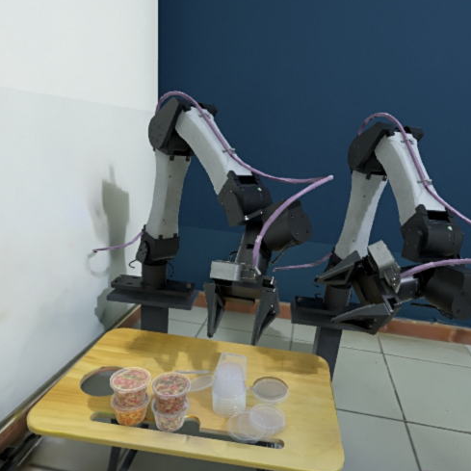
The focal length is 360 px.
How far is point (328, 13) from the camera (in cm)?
102.0
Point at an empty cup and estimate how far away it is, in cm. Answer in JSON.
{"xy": [229, 360], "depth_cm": 54.1}
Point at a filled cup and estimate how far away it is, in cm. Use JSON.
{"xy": [177, 388], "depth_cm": 50.5}
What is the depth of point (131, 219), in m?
1.089
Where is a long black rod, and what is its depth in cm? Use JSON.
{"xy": [33, 439], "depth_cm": 71.1}
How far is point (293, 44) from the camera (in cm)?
105.5
